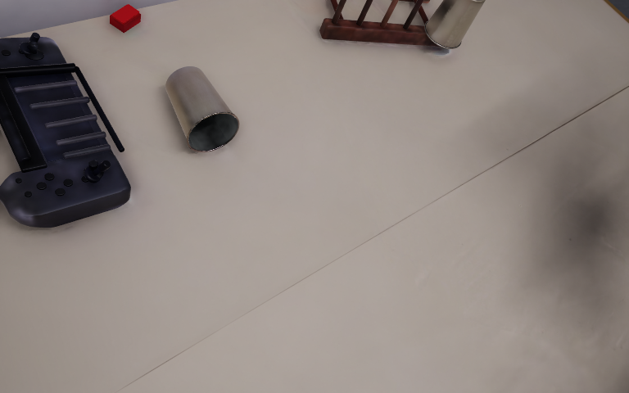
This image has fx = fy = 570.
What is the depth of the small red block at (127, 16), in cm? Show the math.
Actual size ≈ 3.5 cm
Edge pixels: (113, 26), (137, 10)
Size in the image = √((137 − 113)² + (26 − 10)²) = 29 px
Depth = focal length × actual size ÷ size in the image = 570 × 3.5 ÷ 29 = 68.8 cm
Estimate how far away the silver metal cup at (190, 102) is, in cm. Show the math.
Actual size ≈ 9.6 cm
Edge pixels: (170, 75), (223, 146)
Size in the image = √((223 − 170)² + (146 − 75)²) = 89 px
Depth = focal length × actual size ÷ size in the image = 570 × 9.6 ÷ 89 = 61.5 cm
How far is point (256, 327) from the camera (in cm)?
54.4
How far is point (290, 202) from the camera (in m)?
0.634
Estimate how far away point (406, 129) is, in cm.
75.4
